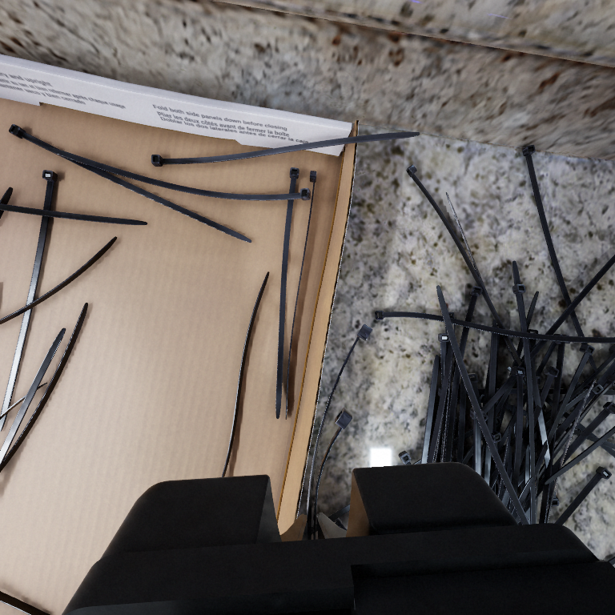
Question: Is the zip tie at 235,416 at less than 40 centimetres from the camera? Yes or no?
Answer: Yes.

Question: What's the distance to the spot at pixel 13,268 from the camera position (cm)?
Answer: ~21.6 centimetres.

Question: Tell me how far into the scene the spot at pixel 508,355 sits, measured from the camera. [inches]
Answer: ~9.5 inches.

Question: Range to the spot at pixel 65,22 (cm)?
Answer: ~17.5 centimetres.

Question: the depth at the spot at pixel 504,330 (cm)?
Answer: ~22.3 centimetres.

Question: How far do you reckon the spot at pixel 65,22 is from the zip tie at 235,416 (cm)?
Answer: ~28.0 centimetres.

